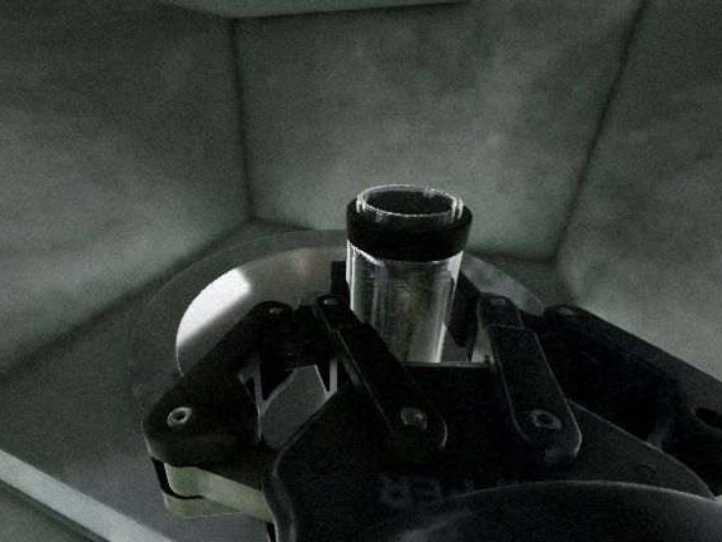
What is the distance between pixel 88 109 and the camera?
0.224m

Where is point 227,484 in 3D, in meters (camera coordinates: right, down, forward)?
(-0.028, 0.044, 0.071)

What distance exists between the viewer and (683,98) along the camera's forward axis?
209 millimetres

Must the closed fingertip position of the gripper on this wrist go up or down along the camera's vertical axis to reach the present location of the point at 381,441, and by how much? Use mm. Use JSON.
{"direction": "down", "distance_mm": 30}

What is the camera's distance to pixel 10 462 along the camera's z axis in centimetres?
16.2

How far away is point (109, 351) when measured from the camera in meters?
0.224

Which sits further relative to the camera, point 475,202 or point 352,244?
point 475,202

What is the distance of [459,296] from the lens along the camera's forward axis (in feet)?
0.471

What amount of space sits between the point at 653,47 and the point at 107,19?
0.359 metres

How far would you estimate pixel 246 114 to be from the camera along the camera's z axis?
0.389 meters

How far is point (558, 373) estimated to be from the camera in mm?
128

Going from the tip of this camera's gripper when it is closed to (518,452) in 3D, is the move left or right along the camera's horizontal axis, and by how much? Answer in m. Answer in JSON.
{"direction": "right", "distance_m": 0.017}

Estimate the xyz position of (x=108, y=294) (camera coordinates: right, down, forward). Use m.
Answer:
(-0.202, 0.018, 0.263)

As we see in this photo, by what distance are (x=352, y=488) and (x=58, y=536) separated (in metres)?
0.223

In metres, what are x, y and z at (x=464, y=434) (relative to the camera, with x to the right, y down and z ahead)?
(0.021, 0.034, 0.079)

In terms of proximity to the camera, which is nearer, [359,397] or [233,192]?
[359,397]

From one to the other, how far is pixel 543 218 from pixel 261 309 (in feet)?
1.069

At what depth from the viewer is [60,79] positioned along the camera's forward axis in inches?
8.05

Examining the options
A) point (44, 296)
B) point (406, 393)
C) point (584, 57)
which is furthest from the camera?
point (584, 57)

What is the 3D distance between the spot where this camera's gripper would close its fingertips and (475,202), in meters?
0.233

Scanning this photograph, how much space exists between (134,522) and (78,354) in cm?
13.3

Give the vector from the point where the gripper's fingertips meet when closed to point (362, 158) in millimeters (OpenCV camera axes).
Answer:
(-13, -122, 207)

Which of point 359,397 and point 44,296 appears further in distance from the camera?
point 44,296

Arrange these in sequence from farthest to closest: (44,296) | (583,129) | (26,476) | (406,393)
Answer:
(583,129)
(44,296)
(26,476)
(406,393)

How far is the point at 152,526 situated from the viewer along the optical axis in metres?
0.139

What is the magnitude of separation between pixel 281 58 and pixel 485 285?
291 millimetres
